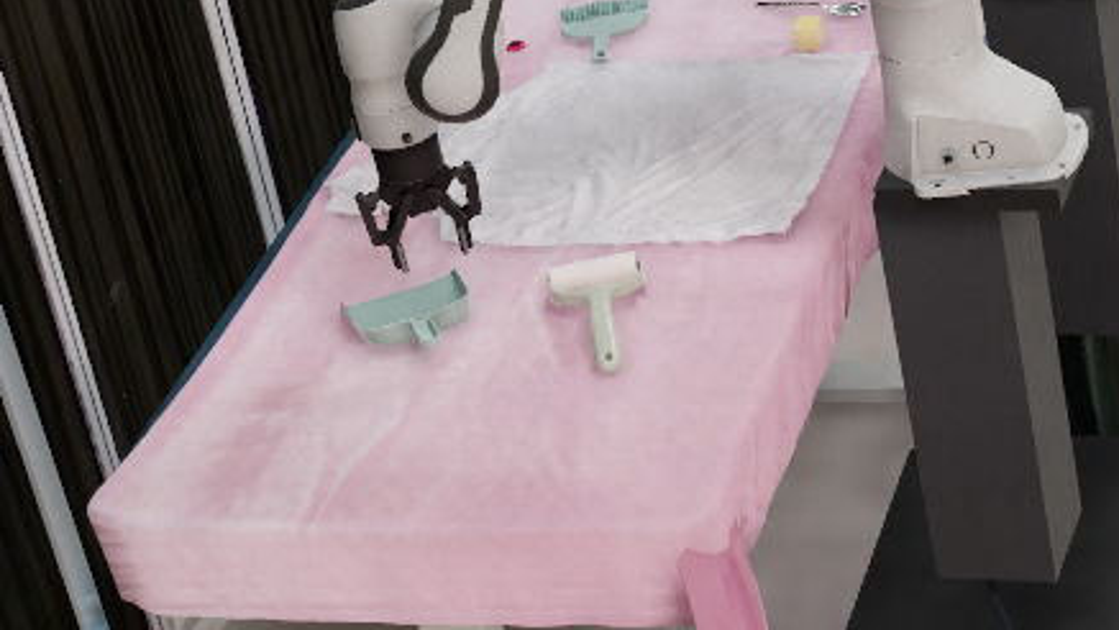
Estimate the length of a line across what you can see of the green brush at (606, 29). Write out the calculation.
Actual span: about 10.8 cm
Endpoints: (563, 37), (644, 24)
Span in the image = sqrt((644 - 563)^2 + (37 - 24)^2) = 82 px
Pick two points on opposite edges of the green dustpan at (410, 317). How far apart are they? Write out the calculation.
Actual span: about 12.8 cm
Endpoints: (361, 334), (468, 299)
Span in the image = sqrt((468 - 361)^2 + (334 - 299)^2) = 113 px
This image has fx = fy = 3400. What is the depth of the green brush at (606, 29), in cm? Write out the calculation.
Distance from the camera = focal length * actual span / span in the image = 3400 * 10.8 / 82 = 447.8 cm
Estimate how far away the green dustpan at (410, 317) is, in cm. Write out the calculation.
Distance from the camera = focal length * actual span / span in the image = 3400 * 12.8 / 113 = 385.1 cm
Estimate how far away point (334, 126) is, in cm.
483.2
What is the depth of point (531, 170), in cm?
418.7
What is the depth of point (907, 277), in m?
3.703
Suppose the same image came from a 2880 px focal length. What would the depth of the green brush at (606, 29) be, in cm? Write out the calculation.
Distance from the camera = focal length * actual span / span in the image = 2880 * 10.8 / 82 = 379.3 cm
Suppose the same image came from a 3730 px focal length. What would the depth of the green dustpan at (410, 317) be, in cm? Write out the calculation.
Distance from the camera = focal length * actual span / span in the image = 3730 * 12.8 / 113 = 422.5 cm
